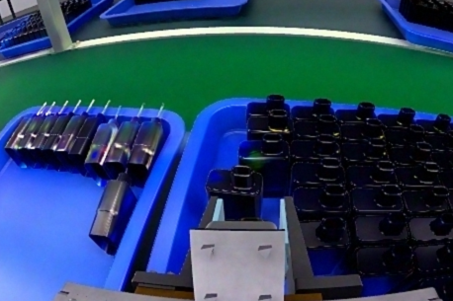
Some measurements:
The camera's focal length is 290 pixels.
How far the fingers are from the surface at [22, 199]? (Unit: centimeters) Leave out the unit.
30.6
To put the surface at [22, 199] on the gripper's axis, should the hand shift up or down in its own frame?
down
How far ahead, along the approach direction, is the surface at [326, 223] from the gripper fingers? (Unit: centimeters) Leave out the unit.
0.9
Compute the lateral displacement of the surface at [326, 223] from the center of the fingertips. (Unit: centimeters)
right: 4.9
